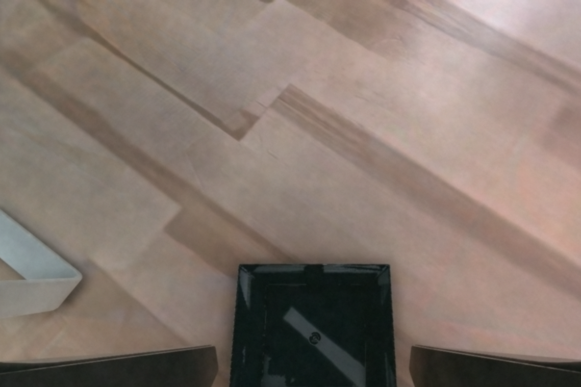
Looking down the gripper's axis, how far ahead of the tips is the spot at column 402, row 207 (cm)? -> ~4.5 centimeters
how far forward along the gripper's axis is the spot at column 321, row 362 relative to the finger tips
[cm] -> ~0.9 centimeters
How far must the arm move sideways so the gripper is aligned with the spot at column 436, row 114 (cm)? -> right: 6.4 centimeters
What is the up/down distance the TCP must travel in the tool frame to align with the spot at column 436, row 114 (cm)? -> up: 8.9 centimeters
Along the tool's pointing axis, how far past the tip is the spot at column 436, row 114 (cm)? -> ~7.0 centimeters
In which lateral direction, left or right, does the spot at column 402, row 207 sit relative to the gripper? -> right
